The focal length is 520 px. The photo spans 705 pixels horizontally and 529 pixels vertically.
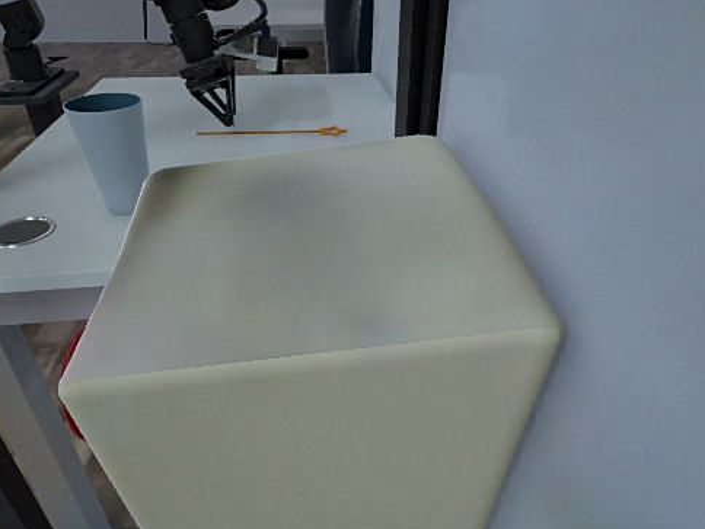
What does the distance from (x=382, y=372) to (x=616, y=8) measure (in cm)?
7.3

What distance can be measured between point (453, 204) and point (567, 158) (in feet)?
0.115

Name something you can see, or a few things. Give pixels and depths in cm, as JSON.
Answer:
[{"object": "cup", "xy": [112, 159], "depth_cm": 57.0}, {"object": "cream box", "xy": [265, 411], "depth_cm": 10.5}]

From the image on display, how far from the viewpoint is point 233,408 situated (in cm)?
10.4

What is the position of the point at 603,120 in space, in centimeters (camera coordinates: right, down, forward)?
(4.2, -2.4, 8.6)

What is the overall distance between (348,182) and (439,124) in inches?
2.20

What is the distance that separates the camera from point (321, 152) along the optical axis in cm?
16.4

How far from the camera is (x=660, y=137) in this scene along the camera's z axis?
7.3cm

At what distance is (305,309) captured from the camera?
4.10 inches

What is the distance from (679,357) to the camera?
0.232 feet

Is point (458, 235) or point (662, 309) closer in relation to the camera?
point (662, 309)

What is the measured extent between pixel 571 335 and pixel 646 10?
56 millimetres

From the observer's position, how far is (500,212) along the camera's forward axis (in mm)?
131

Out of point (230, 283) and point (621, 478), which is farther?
point (230, 283)

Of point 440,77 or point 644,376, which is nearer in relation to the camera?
point 644,376

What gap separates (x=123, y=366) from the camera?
9.7cm

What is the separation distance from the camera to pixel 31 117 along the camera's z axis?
1.073 m

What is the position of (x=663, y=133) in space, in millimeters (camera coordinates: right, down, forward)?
(43, -18, 72)
